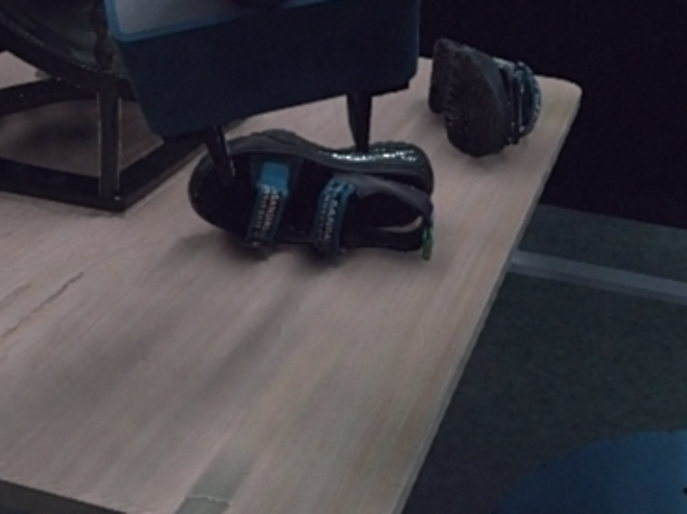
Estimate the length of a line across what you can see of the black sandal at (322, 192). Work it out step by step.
Physical size ≈ 17.1 cm
Opposite edges: (190, 180), (433, 203)
Size in the image = sqrt((433 - 190)^2 + (203 - 180)^2) = 244 px
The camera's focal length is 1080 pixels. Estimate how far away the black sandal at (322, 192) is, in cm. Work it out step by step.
Depth = focal length * physical size / size in the image = 1080 * 17.1 / 244 = 75.7 cm
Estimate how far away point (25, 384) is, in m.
0.605
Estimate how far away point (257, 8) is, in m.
0.486
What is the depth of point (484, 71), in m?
0.938
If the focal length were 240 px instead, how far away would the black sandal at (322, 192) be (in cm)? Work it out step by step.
Depth = focal length * physical size / size in the image = 240 * 17.1 / 244 = 16.8 cm
